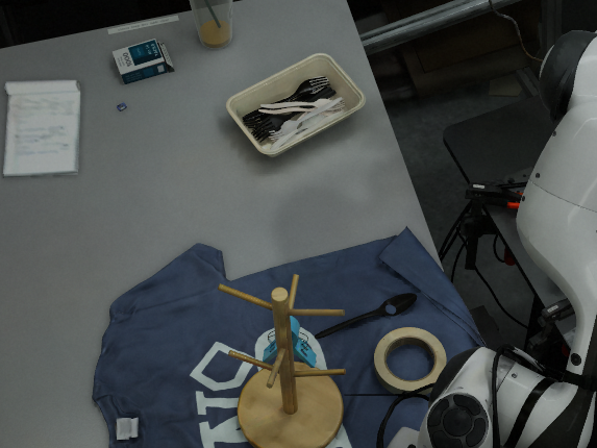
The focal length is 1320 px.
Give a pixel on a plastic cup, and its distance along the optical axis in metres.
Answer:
(219, 15), 2.397 metres

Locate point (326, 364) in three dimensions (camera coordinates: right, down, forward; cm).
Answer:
(4.4, 22.1, 208.6)

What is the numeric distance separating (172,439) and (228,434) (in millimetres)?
86

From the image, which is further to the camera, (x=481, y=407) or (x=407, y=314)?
(x=407, y=314)

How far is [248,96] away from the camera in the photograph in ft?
7.734

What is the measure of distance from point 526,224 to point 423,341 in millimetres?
596

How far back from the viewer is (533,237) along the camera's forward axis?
1.506m

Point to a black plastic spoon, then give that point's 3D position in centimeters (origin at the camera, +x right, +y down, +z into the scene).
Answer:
(396, 301), at (15.9, 12.6, 214.4)

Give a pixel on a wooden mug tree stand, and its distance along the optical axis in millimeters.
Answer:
[271,422], 2017 millimeters

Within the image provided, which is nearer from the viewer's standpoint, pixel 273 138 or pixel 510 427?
pixel 510 427

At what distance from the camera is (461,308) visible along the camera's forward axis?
213.3cm

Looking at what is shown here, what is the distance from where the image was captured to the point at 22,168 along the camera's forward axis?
7.631ft

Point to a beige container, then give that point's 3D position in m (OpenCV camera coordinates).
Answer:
[242, 105], at (-0.101, -0.212, 2.360)

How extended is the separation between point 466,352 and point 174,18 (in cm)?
117.6

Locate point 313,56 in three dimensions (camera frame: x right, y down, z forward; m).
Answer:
(0.026, -0.303, 2.390)

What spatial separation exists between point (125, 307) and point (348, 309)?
365mm

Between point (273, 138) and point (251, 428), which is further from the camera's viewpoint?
point (273, 138)

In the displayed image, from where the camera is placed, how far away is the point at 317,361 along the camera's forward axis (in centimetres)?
208.8

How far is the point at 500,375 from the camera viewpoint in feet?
5.101

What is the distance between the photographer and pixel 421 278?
215.9 cm

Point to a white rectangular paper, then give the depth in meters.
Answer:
[43,140], 2.362 meters

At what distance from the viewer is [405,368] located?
2077mm
